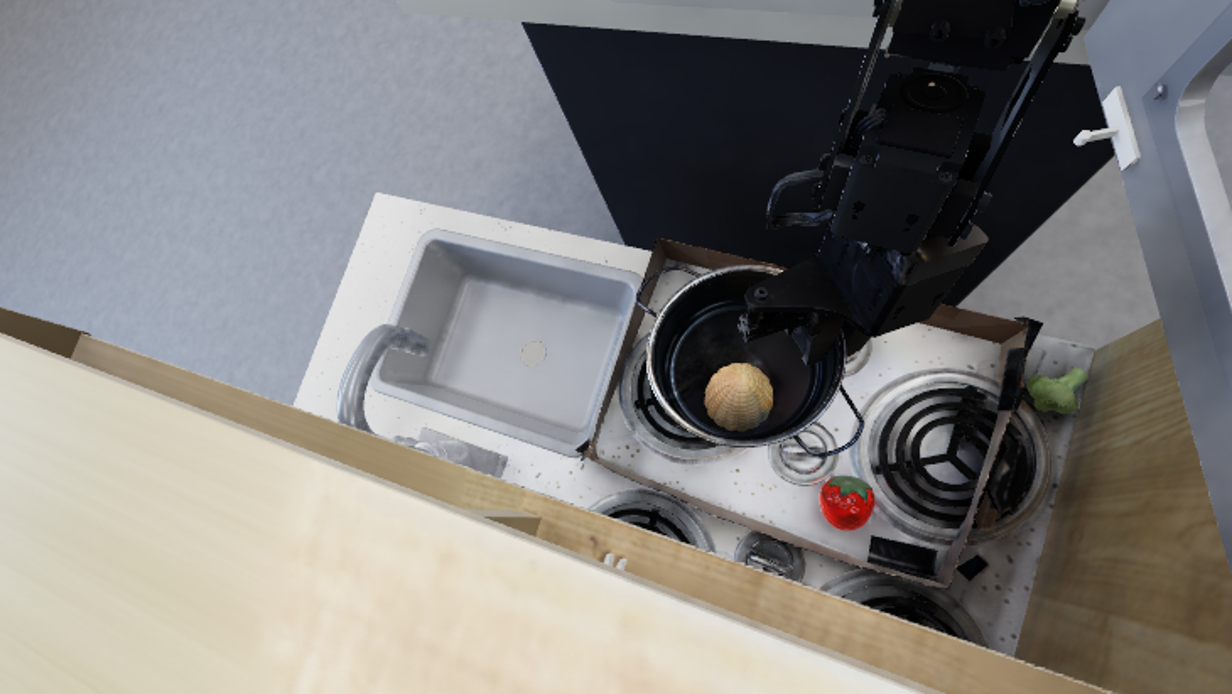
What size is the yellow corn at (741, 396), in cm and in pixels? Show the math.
Real size: about 3.3 cm
Endpoints: (705, 396), (772, 396)
Apparent size = 772 - 705 = 67 px
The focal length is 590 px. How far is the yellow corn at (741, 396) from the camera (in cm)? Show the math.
Depth = focal length * real size / apparent size = 590 * 3.3 / 67 = 29.1 cm
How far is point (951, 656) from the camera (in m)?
0.240
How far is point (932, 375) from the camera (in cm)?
46.8
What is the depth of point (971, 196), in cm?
17.4
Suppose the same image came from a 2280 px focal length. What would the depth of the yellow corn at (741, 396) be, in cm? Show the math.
Depth = focal length * real size / apparent size = 2280 * 3.3 / 67 = 112.3 cm
